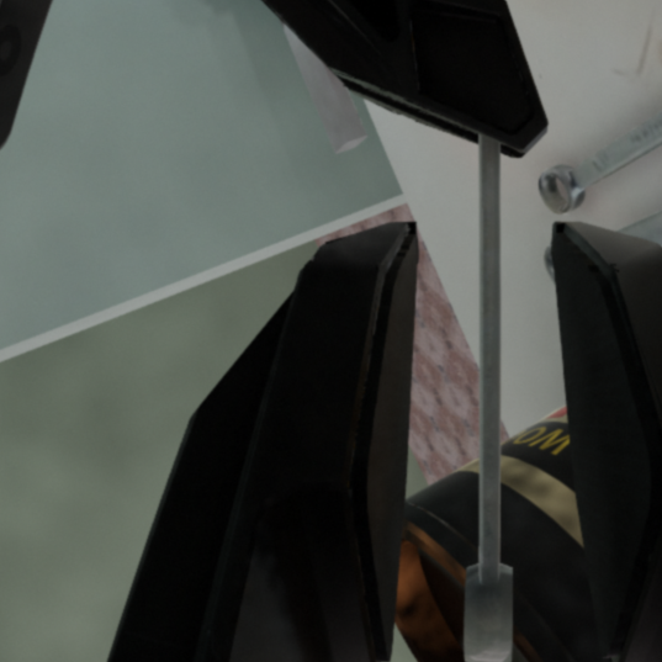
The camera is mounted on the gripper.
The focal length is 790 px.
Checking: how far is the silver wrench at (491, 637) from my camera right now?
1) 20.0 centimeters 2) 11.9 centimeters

2

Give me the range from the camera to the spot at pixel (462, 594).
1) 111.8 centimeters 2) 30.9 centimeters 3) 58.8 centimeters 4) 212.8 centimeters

2

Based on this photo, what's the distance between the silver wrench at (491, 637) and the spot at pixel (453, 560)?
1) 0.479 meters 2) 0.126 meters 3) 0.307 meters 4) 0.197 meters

2

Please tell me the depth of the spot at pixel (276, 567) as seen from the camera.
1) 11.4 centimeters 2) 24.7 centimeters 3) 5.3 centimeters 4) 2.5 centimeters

3

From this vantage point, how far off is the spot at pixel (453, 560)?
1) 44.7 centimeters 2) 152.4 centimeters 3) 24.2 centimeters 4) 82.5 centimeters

3

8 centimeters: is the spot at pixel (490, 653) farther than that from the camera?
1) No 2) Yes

2

